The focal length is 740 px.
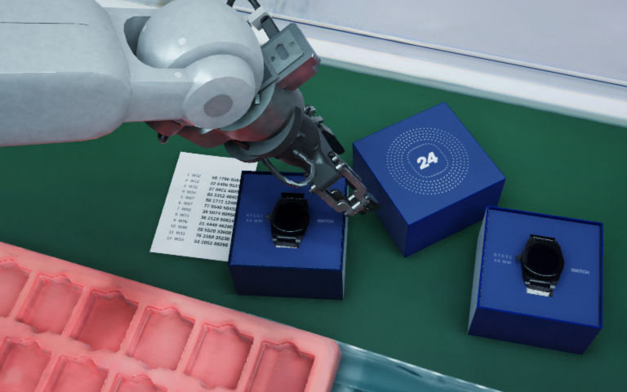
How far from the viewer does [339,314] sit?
0.818 metres

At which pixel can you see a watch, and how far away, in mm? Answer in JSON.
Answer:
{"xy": [547, 269], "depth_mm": 745}

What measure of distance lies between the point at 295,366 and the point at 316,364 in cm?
3.3

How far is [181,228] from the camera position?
0.884m

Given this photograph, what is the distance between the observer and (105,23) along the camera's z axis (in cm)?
51.4

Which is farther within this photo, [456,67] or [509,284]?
[456,67]

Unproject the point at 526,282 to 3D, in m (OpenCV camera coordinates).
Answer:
(0.215, 0.087, 0.746)

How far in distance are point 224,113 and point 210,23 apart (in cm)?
6.6

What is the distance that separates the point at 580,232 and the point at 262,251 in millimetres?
337

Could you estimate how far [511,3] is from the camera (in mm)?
1058

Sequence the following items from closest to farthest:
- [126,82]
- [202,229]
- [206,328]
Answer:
[126,82]
[206,328]
[202,229]

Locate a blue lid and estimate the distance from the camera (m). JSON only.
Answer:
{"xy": [427, 196], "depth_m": 0.804}

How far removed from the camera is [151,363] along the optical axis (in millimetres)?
794

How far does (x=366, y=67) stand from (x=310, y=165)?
38.3cm

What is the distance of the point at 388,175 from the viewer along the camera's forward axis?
821 millimetres

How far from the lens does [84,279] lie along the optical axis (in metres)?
0.822

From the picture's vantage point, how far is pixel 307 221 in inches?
31.09

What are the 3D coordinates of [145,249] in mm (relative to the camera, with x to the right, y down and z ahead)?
(-199, 63, 874)

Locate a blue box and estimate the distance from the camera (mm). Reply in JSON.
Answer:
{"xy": [503, 284], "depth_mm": 749}

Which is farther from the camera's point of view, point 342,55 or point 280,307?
point 342,55
